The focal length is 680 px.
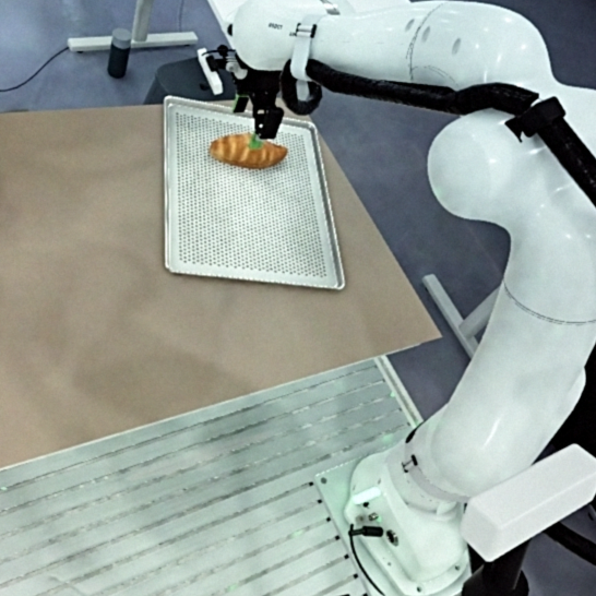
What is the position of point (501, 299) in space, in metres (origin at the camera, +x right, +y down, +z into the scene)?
(0.218, 0.002, 0.736)

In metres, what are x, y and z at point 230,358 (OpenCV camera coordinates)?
(-0.101, 0.091, 1.020)

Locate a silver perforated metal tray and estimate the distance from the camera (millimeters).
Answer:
[171,135], 1234 millimeters

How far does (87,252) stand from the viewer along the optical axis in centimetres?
103.7

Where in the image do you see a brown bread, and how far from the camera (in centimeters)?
(225, 146), 121.8 centimeters

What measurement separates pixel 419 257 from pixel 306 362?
1609mm

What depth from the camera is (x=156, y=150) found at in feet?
3.952

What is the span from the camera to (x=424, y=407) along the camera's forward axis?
2.204 m

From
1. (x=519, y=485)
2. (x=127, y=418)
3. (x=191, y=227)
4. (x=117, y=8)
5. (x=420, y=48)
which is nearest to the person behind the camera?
(x=519, y=485)

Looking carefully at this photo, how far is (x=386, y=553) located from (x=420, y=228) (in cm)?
179.7

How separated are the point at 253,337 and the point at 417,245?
167.2cm

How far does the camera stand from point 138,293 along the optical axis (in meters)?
1.027

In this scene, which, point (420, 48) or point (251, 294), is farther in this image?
point (251, 294)

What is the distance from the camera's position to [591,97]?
689 mm

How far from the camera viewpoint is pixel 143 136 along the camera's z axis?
1.212 m

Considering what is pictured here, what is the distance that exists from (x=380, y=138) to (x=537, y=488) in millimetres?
2676

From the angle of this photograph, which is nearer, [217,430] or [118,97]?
[217,430]

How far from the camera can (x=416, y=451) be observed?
0.947 meters

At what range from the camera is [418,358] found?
2309 millimetres
